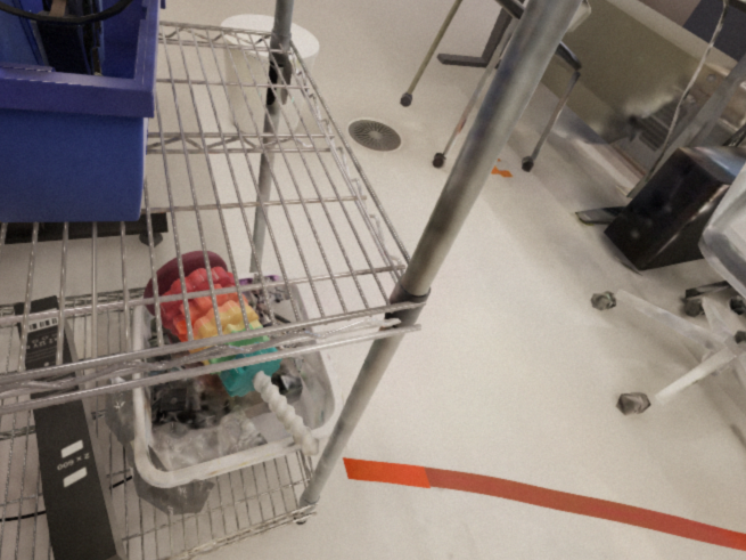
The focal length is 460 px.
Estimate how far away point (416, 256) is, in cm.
37.9
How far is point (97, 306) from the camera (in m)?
0.333
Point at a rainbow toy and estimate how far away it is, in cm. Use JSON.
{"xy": [290, 420], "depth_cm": 69.8}
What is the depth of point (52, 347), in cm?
76.7
